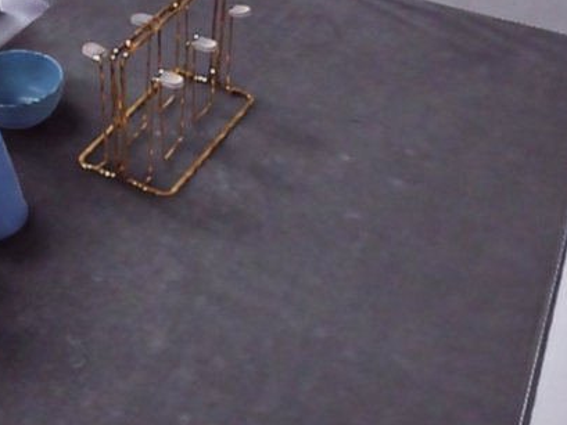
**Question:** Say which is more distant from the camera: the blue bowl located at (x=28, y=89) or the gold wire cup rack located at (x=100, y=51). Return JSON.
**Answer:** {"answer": "blue bowl"}

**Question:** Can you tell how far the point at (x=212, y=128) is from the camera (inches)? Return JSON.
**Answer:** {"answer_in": 40.0}

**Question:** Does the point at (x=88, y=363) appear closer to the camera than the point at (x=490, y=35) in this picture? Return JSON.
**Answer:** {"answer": true}

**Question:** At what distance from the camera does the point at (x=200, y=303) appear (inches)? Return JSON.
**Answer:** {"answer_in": 31.7}

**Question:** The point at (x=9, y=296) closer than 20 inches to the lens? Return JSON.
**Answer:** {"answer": false}

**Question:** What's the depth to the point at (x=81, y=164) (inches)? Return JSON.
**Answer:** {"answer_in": 36.8}

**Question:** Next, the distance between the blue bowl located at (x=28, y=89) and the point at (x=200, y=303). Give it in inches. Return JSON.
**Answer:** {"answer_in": 16.2}

